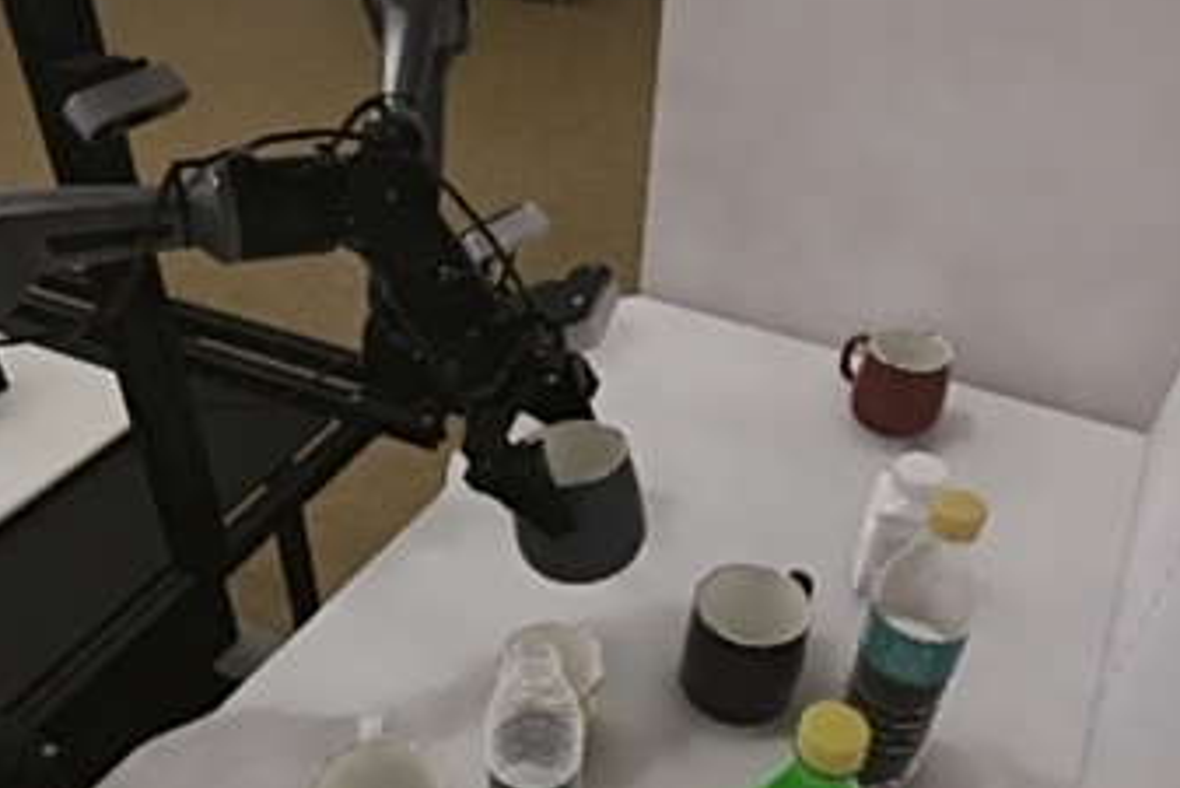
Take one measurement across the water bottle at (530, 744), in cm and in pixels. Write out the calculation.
Physical span ≈ 5.7 cm
Endpoints: (486, 744), (581, 744)
Span in the image = 581 - 486 = 95 px
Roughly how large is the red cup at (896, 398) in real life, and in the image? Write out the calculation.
Physical span ≈ 11.8 cm
Endpoints: (896, 329), (896, 440)
Span in the image = 440 - 329 = 111 px
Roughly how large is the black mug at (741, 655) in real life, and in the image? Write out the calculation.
Physical span ≈ 12.1 cm
Endpoints: (730, 724), (757, 564)
Span in the image = √((757 - 730)² + (724 - 564)²) = 162 px
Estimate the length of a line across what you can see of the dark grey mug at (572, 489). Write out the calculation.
Physical span ≈ 11.5 cm
Endpoints: (558, 424), (594, 584)
Span in the image = √((594 - 558)² + (584 - 424)²) = 164 px
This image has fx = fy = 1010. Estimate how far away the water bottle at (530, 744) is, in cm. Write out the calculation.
Depth = focal length · physical span / span in the image = 1010 · 5.7 / 95 = 60.6 cm
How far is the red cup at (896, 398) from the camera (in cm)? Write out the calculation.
Depth = focal length · physical span / span in the image = 1010 · 11.8 / 111 = 107.4 cm
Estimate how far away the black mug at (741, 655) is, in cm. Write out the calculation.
Depth = focal length · physical span / span in the image = 1010 · 12.1 / 162 = 75.4 cm
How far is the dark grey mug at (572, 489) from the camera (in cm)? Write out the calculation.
Depth = focal length · physical span / span in the image = 1010 · 11.5 / 164 = 70.8 cm
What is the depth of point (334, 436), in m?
1.152
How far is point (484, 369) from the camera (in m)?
0.616
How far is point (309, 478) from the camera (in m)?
1.096
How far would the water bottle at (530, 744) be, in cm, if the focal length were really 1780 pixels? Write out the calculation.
Depth = focal length · physical span / span in the image = 1780 · 5.7 / 95 = 106.8 cm
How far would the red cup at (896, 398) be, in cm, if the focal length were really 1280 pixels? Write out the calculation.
Depth = focal length · physical span / span in the image = 1280 · 11.8 / 111 = 136.1 cm
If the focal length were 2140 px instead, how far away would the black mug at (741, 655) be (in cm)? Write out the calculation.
Depth = focal length · physical span / span in the image = 2140 · 12.1 / 162 = 159.8 cm
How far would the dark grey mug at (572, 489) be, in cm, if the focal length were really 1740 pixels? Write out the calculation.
Depth = focal length · physical span / span in the image = 1740 · 11.5 / 164 = 122.0 cm
